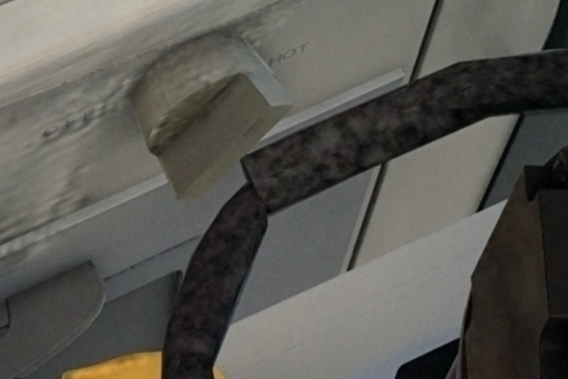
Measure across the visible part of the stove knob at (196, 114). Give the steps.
Actual size ≈ 4.0 cm
Opposite edges: (151, 153), (262, 59)
Apparent size = sqrt((262 - 151)^2 + (153 - 59)^2) = 145 px
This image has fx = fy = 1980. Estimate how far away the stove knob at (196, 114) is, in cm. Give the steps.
Depth = focal length * actual size / apparent size = 1980 * 4.0 / 145 = 54.6 cm
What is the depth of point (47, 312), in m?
0.60
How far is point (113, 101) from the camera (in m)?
0.53
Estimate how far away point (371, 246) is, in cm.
76.3
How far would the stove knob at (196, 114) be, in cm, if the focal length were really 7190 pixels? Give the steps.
Depth = focal length * actual size / apparent size = 7190 * 4.0 / 145 = 198.3 cm
